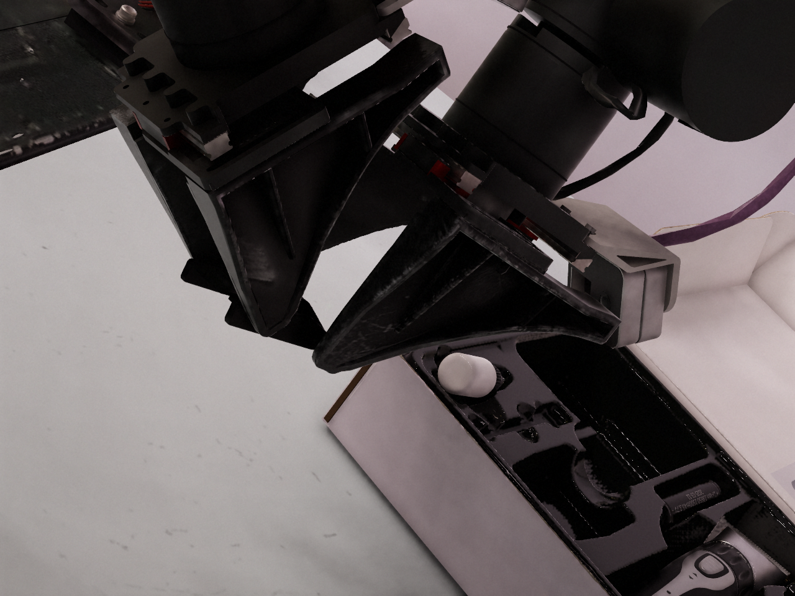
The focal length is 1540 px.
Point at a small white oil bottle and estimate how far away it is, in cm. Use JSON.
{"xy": [464, 367], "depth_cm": 73.7}
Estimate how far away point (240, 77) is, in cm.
52.4
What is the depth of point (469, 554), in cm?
71.4
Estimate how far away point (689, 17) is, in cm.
54.4
